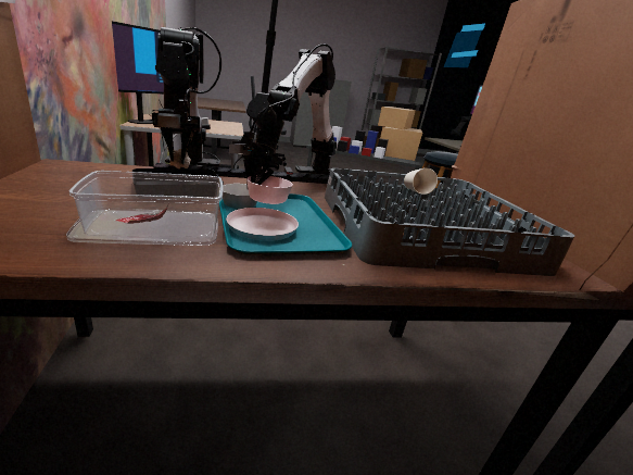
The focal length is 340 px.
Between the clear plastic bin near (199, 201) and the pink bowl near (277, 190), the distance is 19.6 cm.
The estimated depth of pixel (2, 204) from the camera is 76.5 cm.
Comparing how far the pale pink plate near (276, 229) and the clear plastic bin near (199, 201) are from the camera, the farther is the pale pink plate.
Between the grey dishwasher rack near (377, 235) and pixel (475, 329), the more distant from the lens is pixel (475, 329).
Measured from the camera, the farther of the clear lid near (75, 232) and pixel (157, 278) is the clear lid near (75, 232).
